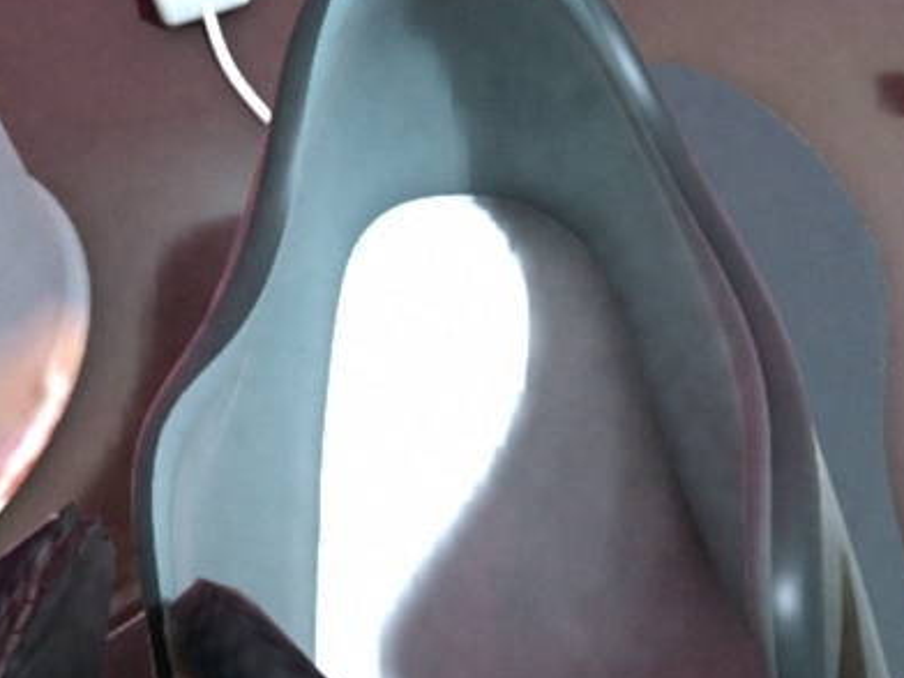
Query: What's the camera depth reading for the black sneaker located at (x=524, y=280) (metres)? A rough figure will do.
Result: Around 0.25 m.
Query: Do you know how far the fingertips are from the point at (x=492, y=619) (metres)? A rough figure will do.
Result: Around 0.10 m.
